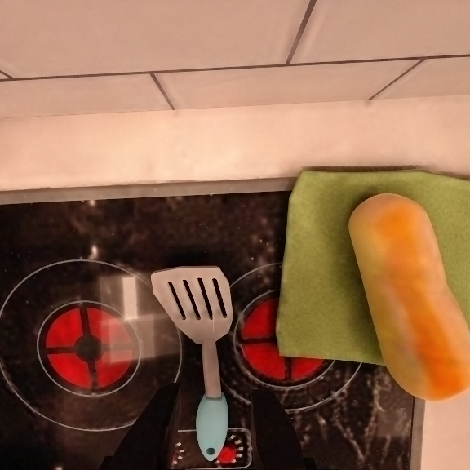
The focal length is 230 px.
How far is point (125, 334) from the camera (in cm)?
13.4
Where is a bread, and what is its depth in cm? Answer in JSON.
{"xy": [380, 243], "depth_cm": 9.6}
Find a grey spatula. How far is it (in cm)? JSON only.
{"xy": [213, 412], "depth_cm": 13.2}
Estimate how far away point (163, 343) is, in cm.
13.5
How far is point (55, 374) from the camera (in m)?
0.138
